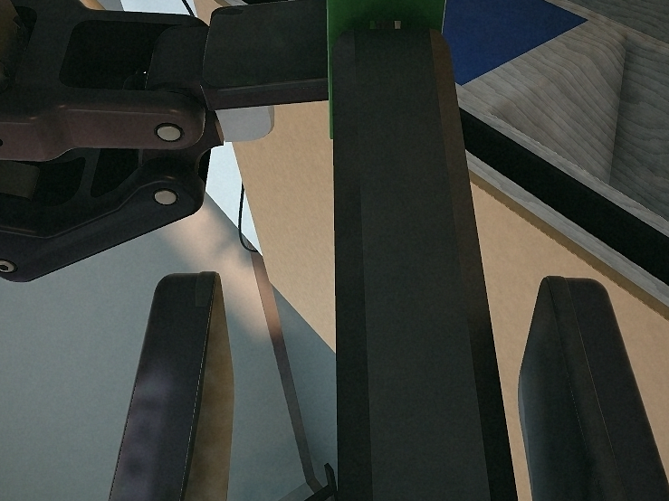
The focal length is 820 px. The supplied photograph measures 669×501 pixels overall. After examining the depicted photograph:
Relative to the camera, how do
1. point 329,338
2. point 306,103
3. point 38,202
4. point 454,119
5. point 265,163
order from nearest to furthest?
1. point 454,119
2. point 38,202
3. point 306,103
4. point 265,163
5. point 329,338

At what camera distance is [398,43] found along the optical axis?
10.7 cm

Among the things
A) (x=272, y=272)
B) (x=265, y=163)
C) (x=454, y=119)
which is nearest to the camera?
(x=454, y=119)

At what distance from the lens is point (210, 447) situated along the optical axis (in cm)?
7.8

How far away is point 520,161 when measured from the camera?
29.8 centimetres

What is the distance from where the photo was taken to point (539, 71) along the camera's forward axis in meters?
0.33

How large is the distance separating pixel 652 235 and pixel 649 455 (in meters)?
0.20

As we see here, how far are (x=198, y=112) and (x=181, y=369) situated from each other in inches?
3.20

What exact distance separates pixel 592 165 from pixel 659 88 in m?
0.05

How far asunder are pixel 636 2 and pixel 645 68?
0.17 metres

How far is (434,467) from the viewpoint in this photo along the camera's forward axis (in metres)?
0.07

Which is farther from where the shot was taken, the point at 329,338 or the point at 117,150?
the point at 329,338

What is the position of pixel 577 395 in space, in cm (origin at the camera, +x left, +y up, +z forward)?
(-2.1, -1.3, 7.3)

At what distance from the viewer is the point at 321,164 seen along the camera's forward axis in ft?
1.28

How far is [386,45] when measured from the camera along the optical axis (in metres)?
0.11

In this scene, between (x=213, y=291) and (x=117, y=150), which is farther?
(x=117, y=150)

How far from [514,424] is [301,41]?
0.798 feet

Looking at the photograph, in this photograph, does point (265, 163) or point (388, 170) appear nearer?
point (388, 170)

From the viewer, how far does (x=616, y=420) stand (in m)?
0.07

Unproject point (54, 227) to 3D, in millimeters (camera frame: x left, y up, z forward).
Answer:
(59, 5, 173)

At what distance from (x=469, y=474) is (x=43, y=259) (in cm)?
13.5

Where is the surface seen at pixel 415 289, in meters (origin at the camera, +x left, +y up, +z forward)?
(-0.008, -0.004, 0.083)

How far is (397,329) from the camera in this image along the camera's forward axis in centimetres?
8.0
